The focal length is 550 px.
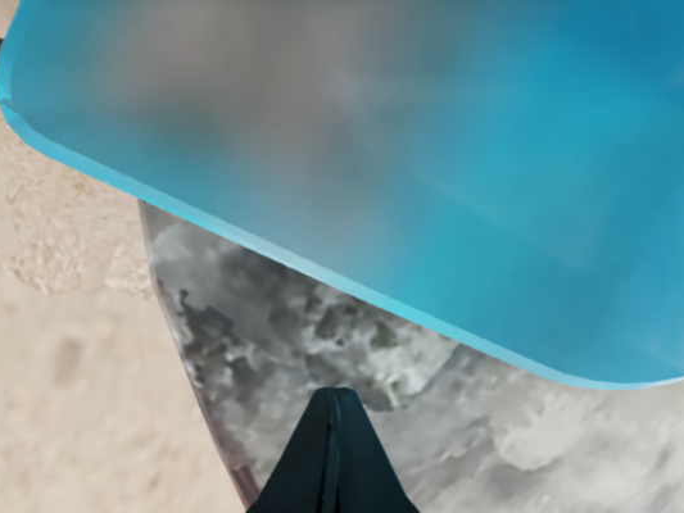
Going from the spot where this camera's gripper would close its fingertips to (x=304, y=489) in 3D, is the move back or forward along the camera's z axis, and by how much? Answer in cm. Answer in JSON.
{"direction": "back", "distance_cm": 3.3}

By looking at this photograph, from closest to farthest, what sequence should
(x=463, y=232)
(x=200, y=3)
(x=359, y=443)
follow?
(x=359, y=443) < (x=200, y=3) < (x=463, y=232)

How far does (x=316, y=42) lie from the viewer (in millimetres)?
109

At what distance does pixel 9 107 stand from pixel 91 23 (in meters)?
0.022

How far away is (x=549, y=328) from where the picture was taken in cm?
13.8

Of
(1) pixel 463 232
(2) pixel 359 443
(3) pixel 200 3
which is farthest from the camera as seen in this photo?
(1) pixel 463 232

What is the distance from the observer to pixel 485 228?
127 millimetres

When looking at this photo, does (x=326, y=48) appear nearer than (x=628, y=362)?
Yes

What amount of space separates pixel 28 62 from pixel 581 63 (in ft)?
0.363

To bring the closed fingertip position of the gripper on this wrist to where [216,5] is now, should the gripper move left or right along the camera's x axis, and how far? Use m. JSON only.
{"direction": "left", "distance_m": 0.022}

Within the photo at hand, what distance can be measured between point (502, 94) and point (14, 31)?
0.313ft

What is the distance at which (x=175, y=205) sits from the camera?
11.4 centimetres

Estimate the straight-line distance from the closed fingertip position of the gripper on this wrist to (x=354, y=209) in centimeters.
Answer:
4.5

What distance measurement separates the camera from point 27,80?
0.101m

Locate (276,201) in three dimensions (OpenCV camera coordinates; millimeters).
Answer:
(-14, -11, 116)

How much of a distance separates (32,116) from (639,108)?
0.417 feet

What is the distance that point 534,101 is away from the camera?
12.1 cm

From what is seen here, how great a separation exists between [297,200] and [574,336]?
0.257 ft

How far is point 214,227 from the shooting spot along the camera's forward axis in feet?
0.385

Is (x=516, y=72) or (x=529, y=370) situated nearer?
(x=516, y=72)

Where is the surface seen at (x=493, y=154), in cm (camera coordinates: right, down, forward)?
(3.3, -2.2, 12.2)

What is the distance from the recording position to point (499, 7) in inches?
4.47

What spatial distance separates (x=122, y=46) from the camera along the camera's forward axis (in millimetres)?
102

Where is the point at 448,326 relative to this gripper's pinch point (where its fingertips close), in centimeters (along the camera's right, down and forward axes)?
(2.7, -1.2, 3.4)

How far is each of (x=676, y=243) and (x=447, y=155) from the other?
0.215ft

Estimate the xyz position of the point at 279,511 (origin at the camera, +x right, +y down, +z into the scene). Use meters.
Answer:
(-0.007, 0.028, 0.061)

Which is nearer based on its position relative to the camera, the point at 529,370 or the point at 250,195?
the point at 250,195
